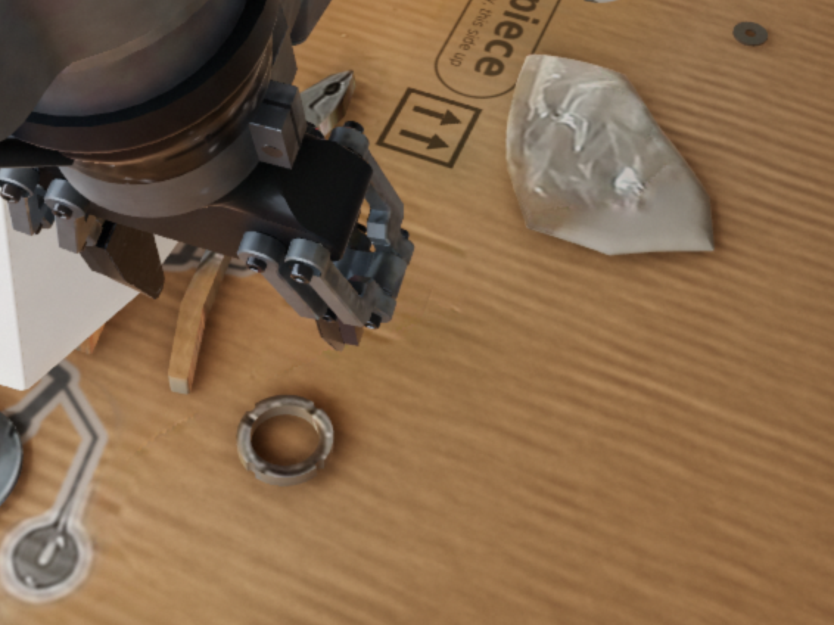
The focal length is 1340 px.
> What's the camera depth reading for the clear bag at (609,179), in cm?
Around 62.5 centimetres.
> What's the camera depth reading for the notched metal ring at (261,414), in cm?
Around 54.3 centimetres.
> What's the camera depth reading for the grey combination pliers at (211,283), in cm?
Around 58.3 centimetres.
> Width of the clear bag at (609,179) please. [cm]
Probably around 8.3 centimetres.
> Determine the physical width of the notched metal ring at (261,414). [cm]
Best guess: 3.9 centimetres.
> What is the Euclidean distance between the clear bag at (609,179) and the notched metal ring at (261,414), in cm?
That's roughly 20.2 centimetres.
